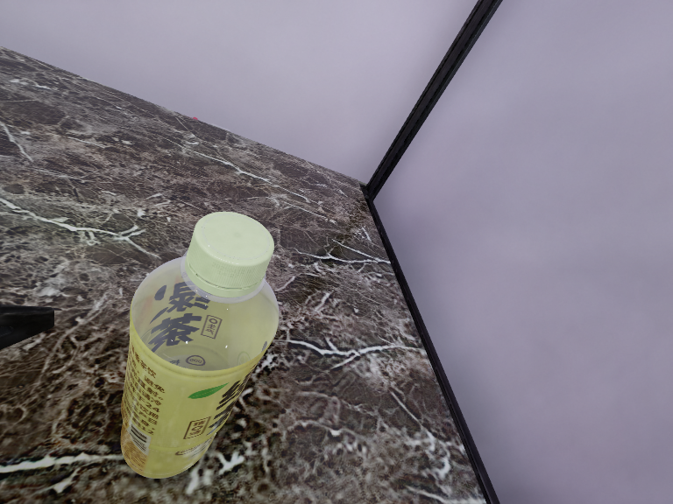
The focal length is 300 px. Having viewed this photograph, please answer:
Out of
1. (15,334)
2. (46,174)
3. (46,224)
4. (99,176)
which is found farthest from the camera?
(99,176)

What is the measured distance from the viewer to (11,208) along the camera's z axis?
307mm

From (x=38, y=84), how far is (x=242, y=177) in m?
0.325

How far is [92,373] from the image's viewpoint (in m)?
0.240

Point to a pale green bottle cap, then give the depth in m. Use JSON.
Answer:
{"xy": [204, 259], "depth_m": 0.103}

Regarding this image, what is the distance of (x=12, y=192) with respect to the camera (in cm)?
31.9

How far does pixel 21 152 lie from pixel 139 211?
0.147 meters

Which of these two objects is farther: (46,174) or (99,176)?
(99,176)

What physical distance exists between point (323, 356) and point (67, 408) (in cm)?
22.1

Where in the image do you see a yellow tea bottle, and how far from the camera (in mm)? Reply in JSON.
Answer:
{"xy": [189, 344], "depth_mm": 114}

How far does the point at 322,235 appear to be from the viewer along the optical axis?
20.39 inches

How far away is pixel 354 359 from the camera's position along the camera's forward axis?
364 mm

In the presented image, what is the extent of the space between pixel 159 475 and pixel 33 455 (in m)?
0.080

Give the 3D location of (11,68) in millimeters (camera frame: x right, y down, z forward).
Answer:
(-497, -281, 464)

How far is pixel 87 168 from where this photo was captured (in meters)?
0.390

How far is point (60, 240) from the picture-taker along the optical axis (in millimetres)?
306

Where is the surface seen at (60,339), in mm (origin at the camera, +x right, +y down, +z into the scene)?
(-225, 71, 247)

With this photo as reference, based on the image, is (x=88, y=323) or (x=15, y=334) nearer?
(x=15, y=334)

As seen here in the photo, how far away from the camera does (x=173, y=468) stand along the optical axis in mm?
197
